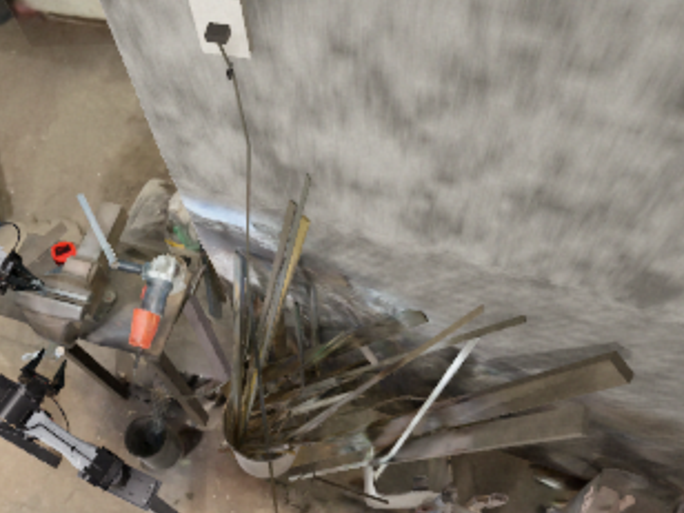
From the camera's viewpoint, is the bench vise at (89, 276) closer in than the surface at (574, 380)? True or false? false
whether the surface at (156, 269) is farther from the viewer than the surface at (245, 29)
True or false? true
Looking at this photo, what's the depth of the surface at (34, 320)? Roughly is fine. Maybe 6 feet.
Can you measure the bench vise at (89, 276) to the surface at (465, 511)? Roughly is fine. Roughly 4 feet in a straight line.
